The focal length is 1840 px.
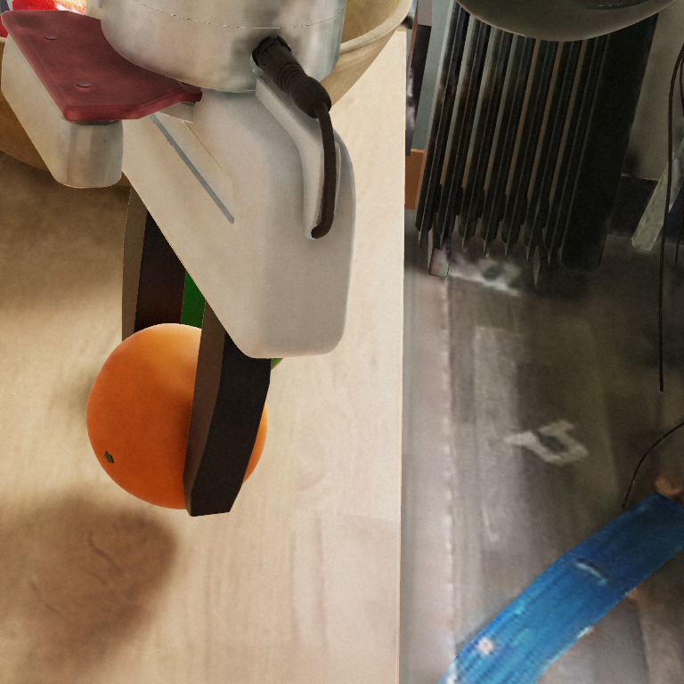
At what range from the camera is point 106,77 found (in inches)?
25.07

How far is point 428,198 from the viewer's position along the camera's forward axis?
2.676 metres

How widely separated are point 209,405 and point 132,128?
0.116 metres

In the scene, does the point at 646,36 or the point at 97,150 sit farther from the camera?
the point at 646,36

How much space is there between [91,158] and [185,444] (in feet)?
0.457

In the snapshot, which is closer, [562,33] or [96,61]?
[562,33]

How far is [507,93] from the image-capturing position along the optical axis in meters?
2.625

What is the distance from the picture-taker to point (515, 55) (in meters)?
2.593

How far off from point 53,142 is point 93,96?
0.020 metres

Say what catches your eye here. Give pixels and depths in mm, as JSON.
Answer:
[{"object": "heater", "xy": [560, 122], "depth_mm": 2607}]

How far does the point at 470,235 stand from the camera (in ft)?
8.878

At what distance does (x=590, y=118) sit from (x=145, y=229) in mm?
1962

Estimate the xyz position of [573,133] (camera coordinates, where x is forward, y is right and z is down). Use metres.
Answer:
(2.643, 0.332, -0.300)

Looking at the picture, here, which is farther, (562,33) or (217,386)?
(217,386)

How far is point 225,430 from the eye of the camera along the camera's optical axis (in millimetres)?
684

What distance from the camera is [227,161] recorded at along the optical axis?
24.43 inches

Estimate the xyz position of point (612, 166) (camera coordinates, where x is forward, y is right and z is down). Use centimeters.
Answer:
(263.2, 38.6, -25.0)

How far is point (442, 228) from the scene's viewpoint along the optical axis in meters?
2.728
